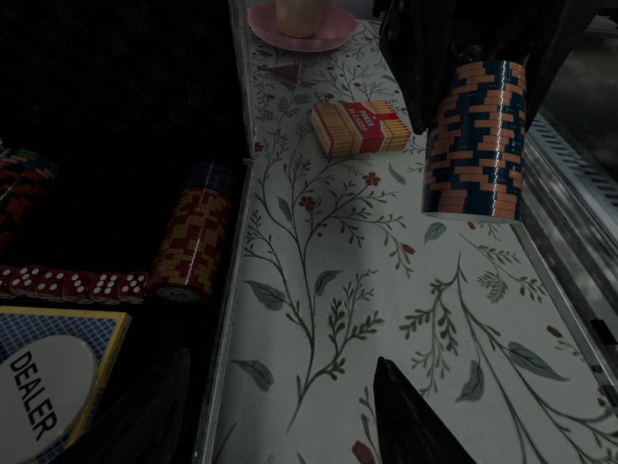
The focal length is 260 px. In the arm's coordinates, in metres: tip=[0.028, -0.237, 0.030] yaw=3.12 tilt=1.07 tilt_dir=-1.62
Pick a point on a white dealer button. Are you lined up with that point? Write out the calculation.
White dealer button: at (50, 375)
Where the gripper would land if lowered vertically: (276, 388)
Offset right in the image ≈ -0.107 m
Offset up in the image ≈ -0.002 m
Image right, in the arm's axes = (cos(yaw), sin(yaw)) = (cos(3.12), sin(3.12)) = (-1.000, 0.022)
Image up, in the arm's axes = (-sin(yaw), cos(yaw)) = (-0.022, -1.000)
Move = offset right × image right + offset up × image up = -0.107 × (-1.000, 0.022) + (-0.002) × (-0.022, -1.000) = (0.107, 0.000) m
Target = tip + move = (0.028, -0.237) + (0.107, 0.000) = (0.135, -0.237) m
Length of the move = √(0.107² + 0.000²) = 0.107 m
Lined up (within 0.02 m)? 0.107 ≥ 0.02, so no
